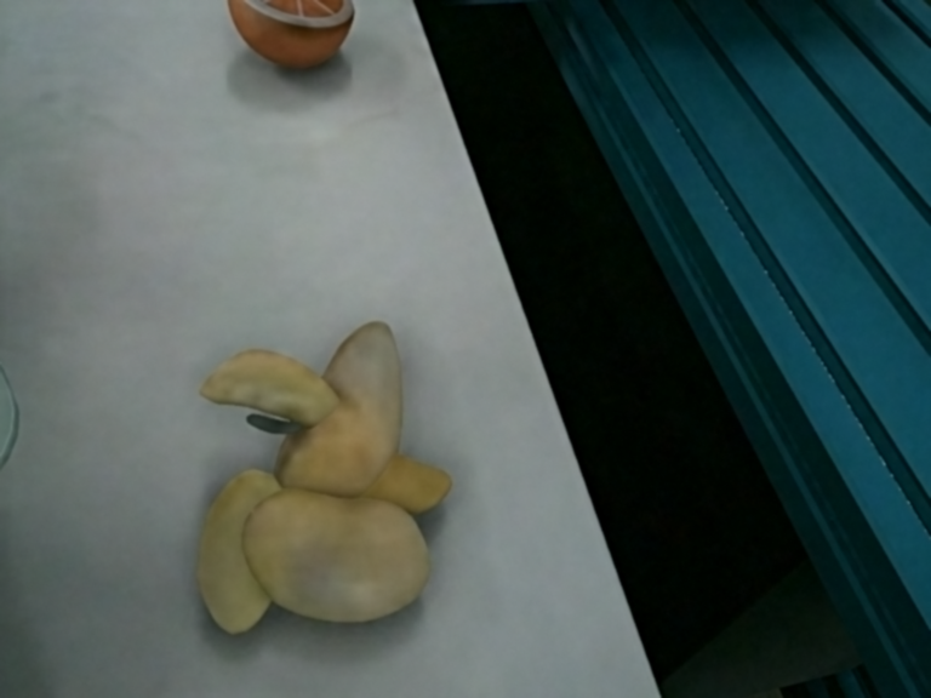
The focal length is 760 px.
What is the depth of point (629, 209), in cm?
40.3
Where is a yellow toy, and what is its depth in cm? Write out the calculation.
Pixel: (321, 513)
Edges: (307, 366), (333, 621)
Size in the image = sqrt((333 - 307)^2 + (621 - 366)^2) = 256 px
Physical size ≈ 6.9 cm
Depth = focal length * physical size / size in the image = 760 * 6.9 / 256 = 20.5 cm
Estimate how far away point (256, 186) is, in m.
0.322
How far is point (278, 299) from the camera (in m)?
0.286
